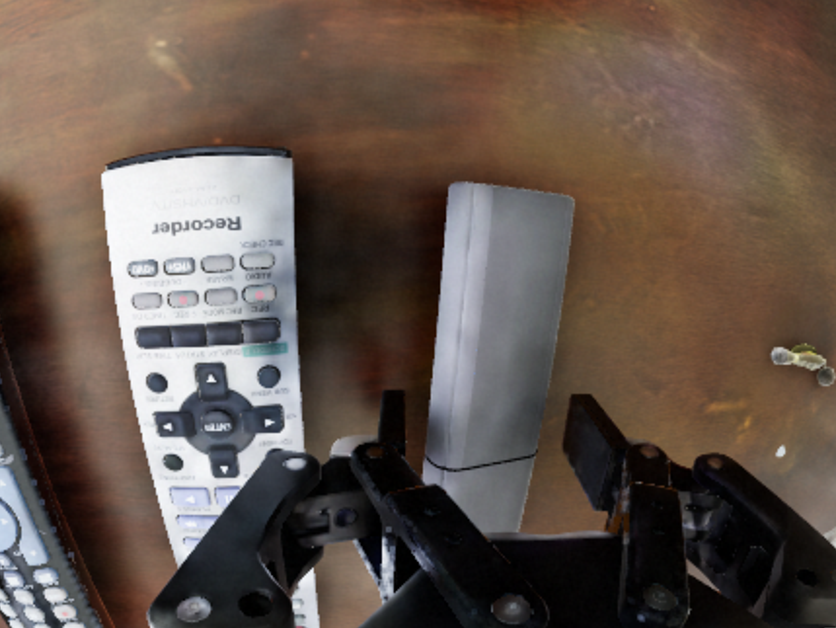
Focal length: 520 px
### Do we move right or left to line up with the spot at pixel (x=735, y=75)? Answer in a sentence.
It's right for the spot at pixel (x=735, y=75).

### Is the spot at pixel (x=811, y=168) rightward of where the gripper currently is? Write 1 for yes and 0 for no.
1

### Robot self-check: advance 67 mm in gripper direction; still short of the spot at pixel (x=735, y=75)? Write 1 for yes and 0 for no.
0

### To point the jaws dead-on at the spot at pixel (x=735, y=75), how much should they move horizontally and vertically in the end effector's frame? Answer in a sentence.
Go 107 mm right and 130 mm up.

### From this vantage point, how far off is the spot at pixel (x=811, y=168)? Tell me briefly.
Around 173 mm.

